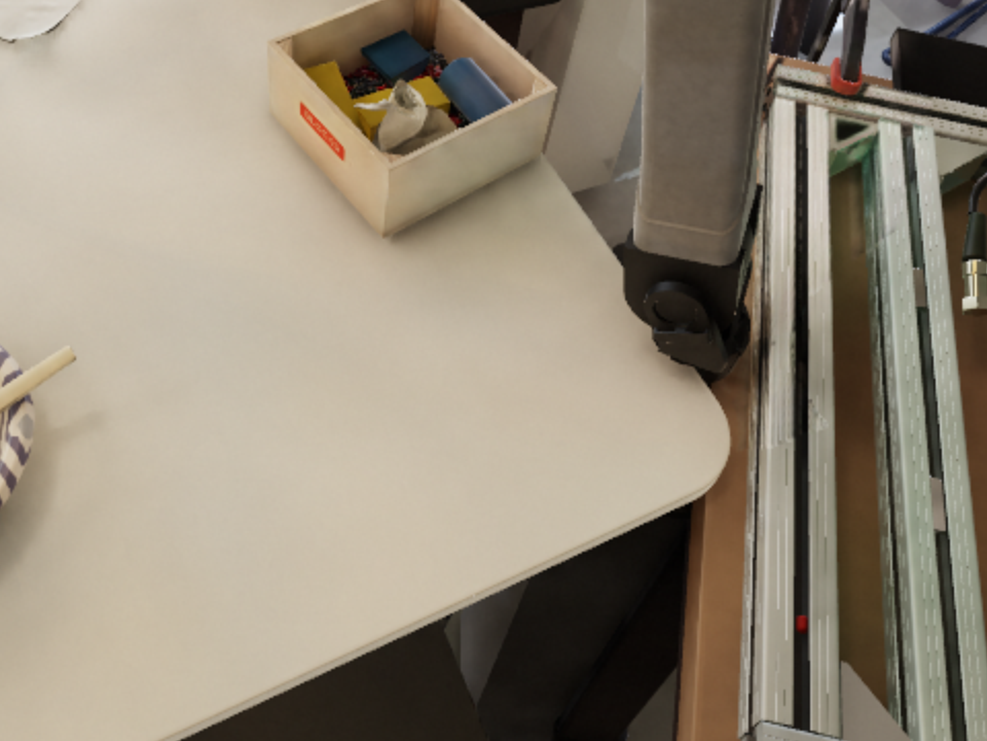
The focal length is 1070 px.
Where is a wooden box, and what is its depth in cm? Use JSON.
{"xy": [340, 36], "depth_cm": 71.3}
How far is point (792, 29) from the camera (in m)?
1.619
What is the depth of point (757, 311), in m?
0.675
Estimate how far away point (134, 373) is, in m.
0.594
